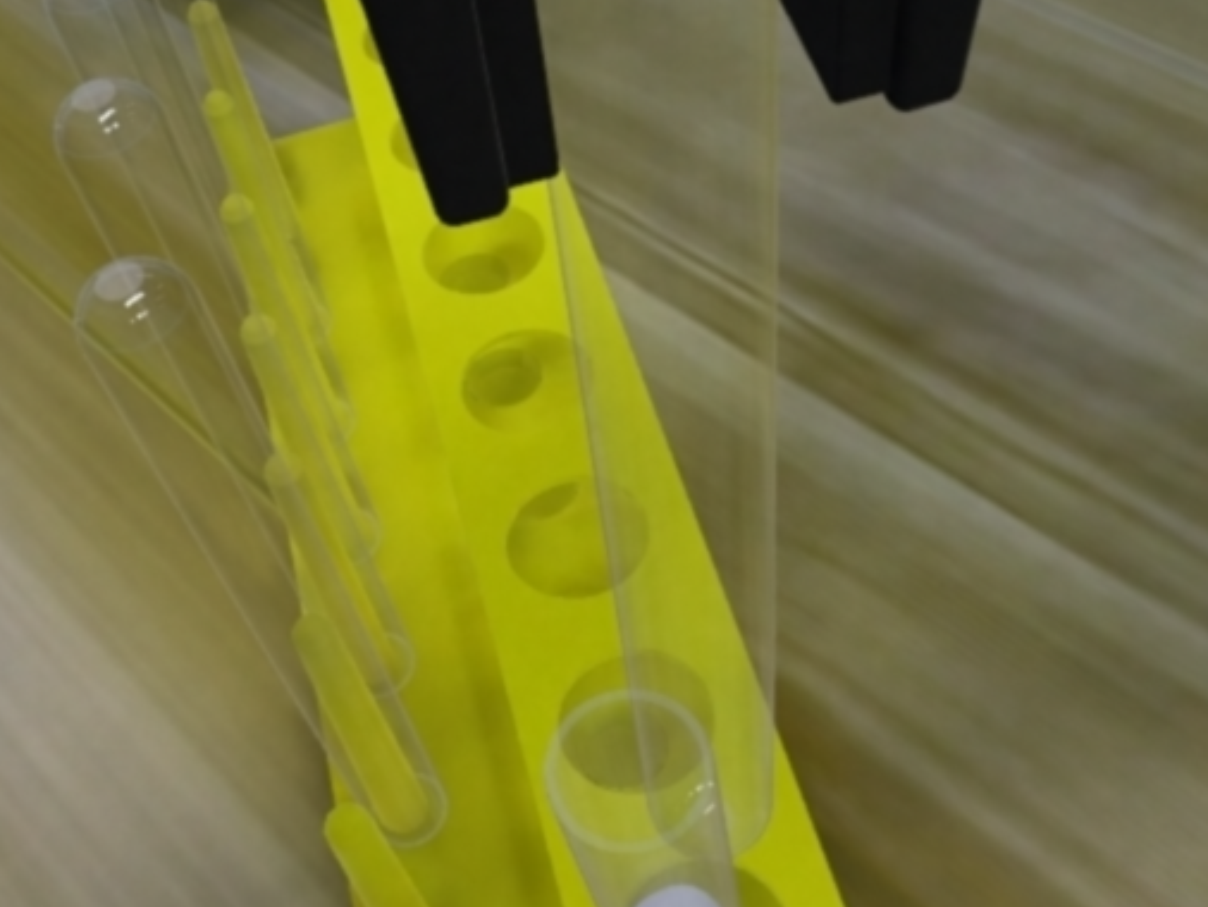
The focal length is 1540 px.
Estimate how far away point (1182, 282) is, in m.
0.35
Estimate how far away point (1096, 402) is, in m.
0.34
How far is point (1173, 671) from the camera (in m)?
0.30
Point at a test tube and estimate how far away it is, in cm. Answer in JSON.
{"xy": [674, 853], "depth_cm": 13.2}
